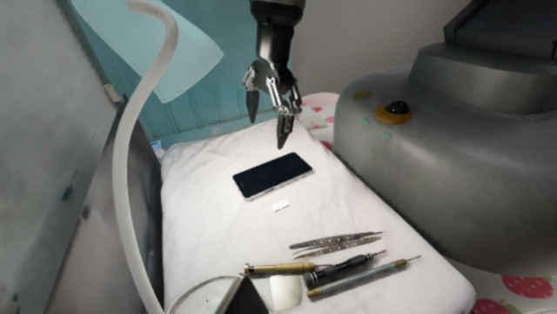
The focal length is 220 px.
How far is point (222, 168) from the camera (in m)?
0.473
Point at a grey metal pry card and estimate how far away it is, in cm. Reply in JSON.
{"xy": [281, 289], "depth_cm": 27.2}
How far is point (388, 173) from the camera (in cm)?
40.0
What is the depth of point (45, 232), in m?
0.383
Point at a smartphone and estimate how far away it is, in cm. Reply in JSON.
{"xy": [276, 169], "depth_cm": 44.5}
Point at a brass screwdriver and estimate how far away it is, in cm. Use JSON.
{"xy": [264, 269], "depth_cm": 28.4}
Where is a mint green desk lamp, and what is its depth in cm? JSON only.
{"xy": [126, 23], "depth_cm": 17.5}
